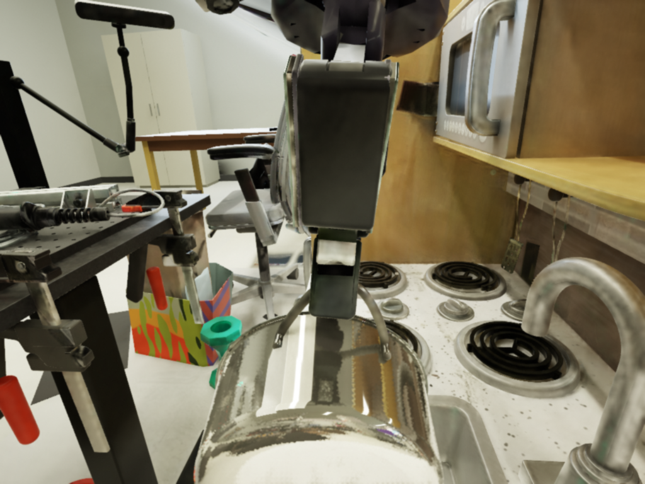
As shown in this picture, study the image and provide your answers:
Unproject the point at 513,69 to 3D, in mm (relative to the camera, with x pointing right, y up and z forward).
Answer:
(166, 151, 304)

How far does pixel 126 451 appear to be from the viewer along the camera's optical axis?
58.1 centimetres

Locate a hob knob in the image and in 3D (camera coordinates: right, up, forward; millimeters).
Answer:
[455,308], at (197, -99, 518)

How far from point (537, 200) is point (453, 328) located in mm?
231

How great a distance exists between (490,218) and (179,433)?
101.3cm

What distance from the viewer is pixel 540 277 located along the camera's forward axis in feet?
0.86

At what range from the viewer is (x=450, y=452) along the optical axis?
1.215 feet

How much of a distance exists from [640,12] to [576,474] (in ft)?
1.13

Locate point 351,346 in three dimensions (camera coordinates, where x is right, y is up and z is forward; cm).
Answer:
(1.4, -5.0, 16.8)

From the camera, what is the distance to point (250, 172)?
75.85 inches

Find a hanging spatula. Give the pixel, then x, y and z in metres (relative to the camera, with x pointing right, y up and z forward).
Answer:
(515, 254), at (0.287, -0.019, 0.518)

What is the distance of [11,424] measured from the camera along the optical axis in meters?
0.38

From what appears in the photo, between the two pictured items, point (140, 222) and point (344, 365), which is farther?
point (140, 222)

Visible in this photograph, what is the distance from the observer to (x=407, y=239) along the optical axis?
68.4 cm

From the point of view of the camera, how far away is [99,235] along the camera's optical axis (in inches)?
18.78

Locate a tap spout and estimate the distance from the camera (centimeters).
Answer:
(562, 273), 24.0 centimeters

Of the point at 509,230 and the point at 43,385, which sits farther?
the point at 43,385

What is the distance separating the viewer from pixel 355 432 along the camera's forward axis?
0.14m

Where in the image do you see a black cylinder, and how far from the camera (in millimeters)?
(10,220), 436 millimeters

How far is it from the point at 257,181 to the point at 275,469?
1.84 meters

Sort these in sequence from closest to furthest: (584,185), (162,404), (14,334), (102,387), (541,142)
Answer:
(584,185)
(541,142)
(14,334)
(102,387)
(162,404)

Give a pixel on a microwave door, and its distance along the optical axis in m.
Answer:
(500, 62), 0.332 m
